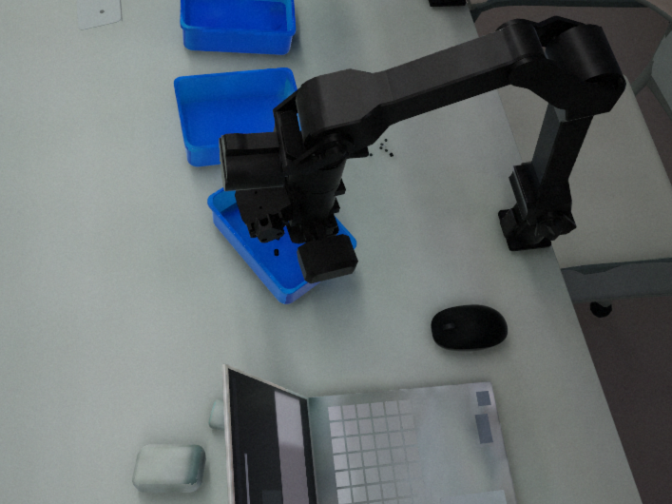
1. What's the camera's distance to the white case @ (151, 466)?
Approximately 752 millimeters.
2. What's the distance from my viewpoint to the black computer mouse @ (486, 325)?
Its depth is about 903 millimeters.
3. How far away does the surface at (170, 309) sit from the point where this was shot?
Roughly 886 millimeters from the viewpoint.
